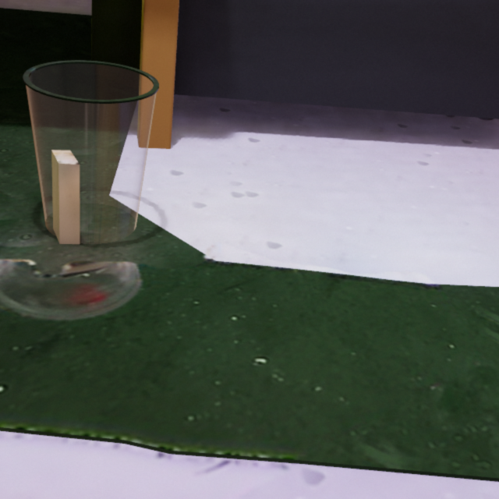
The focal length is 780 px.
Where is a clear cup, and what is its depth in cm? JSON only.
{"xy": [87, 125], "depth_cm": 60.4}
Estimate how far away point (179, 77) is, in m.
0.90
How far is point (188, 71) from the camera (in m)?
0.90
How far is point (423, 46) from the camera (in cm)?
93.4
